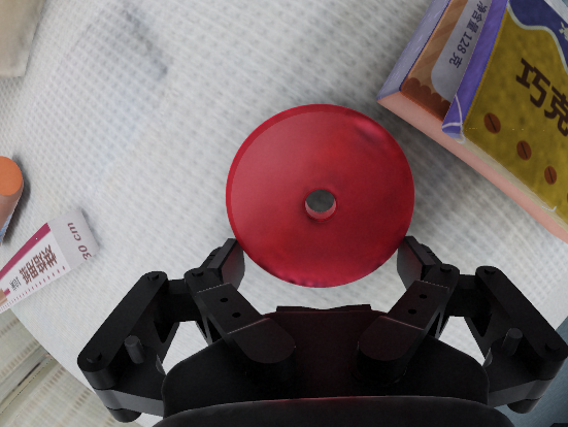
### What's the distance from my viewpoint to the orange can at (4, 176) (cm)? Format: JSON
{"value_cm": 17.9}

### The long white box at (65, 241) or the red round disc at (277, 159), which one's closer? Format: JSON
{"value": "red round disc"}

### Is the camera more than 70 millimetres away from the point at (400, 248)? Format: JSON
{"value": true}

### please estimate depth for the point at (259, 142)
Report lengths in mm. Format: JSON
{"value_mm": 126}

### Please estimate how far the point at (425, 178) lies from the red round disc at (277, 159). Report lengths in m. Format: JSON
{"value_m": 0.100}

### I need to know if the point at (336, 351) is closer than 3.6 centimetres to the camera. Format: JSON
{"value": false}

